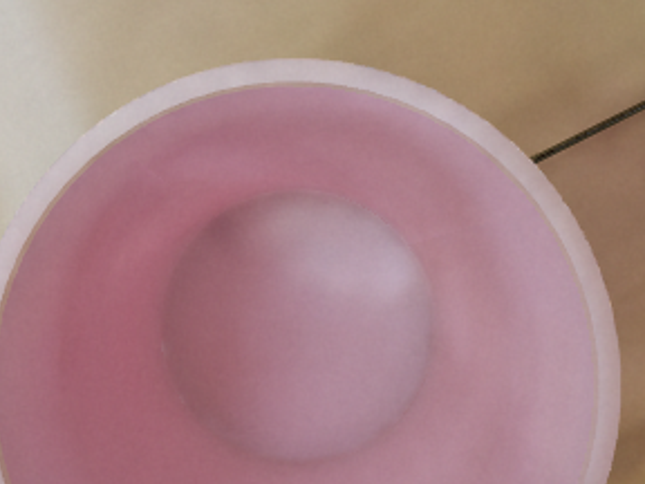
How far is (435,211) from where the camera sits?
18.2 centimetres

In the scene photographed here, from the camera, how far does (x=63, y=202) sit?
135 mm

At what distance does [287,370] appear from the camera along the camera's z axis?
22.9 centimetres

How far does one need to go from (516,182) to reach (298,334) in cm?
10.3

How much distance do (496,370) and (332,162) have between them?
0.142 feet

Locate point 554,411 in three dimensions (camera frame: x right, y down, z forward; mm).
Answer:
(30, 22, 147)

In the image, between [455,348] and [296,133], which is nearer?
[296,133]

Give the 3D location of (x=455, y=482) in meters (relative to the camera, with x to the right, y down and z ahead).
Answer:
(0.021, 0.037, 0.174)

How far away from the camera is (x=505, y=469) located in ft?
0.521

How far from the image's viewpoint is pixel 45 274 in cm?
14.4

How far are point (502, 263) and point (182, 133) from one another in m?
0.050

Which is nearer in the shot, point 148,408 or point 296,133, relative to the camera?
point 296,133

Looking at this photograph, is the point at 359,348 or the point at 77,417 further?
the point at 359,348

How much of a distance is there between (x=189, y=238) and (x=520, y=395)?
86 millimetres

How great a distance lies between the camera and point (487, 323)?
18.3 cm

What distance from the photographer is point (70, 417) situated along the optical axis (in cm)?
16.0

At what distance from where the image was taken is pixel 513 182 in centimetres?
13.4
